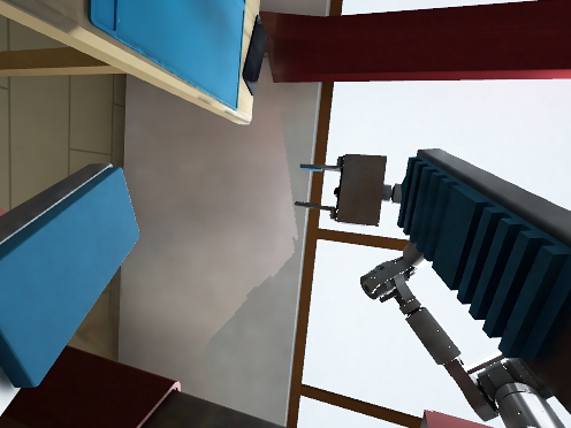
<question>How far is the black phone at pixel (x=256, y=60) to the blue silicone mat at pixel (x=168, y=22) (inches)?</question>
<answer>Around 12.5 inches.</answer>
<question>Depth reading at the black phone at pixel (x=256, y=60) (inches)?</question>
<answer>Around 27.4 inches.</answer>
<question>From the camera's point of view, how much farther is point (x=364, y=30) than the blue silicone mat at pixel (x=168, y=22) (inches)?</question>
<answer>Around 26.2 inches.</answer>
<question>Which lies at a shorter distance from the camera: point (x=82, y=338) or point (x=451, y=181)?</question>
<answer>Point (x=451, y=181).</answer>
